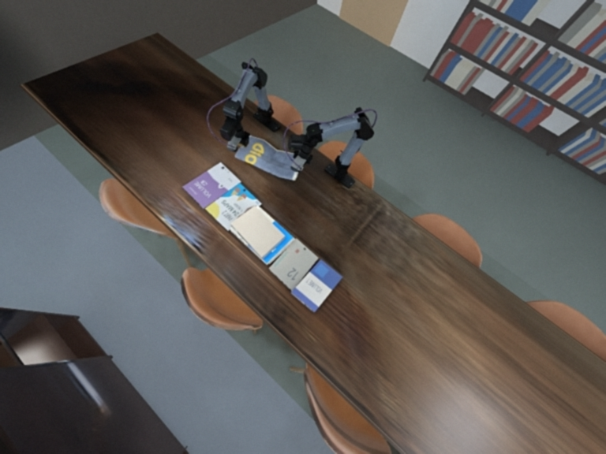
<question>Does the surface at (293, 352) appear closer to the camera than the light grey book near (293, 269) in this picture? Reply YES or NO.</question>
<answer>NO</answer>
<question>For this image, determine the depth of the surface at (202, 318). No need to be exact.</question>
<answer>1.0 meters or so.</answer>
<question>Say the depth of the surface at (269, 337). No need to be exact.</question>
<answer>Roughly 1.7 meters.</answer>
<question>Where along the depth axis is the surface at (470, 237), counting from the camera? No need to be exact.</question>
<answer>Approximately 1.4 meters.</answer>
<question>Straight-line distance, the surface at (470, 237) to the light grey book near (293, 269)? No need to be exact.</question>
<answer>That's roughly 1.0 meters.</answer>
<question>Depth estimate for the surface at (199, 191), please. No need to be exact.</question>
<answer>About 1.3 meters from the camera.</answer>
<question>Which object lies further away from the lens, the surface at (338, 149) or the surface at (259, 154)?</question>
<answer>That's the surface at (338, 149).</answer>
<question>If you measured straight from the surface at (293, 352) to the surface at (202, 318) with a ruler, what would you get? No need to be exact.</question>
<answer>Roughly 0.9 meters in a straight line.</answer>
